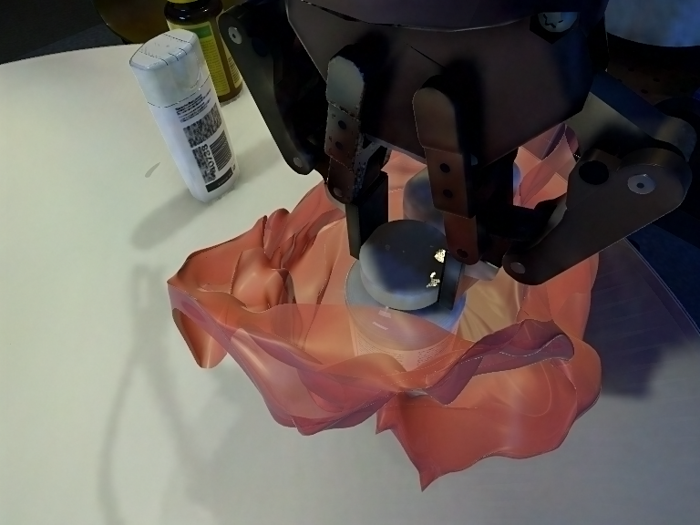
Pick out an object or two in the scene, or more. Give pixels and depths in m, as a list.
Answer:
- white bottle (210, 139): 0.339 m

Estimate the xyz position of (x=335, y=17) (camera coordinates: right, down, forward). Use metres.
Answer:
(-0.004, -0.062, 0.119)

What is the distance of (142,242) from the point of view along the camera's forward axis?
1.166ft

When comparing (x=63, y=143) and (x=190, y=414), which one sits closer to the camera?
(x=190, y=414)

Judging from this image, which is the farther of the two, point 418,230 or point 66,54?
point 66,54

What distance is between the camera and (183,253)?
1.139ft

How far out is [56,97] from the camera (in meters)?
0.473

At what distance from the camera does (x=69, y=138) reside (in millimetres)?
433

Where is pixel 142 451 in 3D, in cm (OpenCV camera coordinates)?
(-11.8, 10.8, 26.5)

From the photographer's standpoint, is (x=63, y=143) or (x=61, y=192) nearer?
(x=61, y=192)

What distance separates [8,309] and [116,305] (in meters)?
0.077

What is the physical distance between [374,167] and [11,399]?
272 mm

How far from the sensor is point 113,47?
523mm

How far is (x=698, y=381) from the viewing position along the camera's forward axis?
10.73 inches

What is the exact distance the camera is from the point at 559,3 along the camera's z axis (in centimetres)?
8.1

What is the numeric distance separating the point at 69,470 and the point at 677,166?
1.018 feet

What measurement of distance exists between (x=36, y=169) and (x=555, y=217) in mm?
440

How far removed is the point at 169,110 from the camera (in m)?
0.304
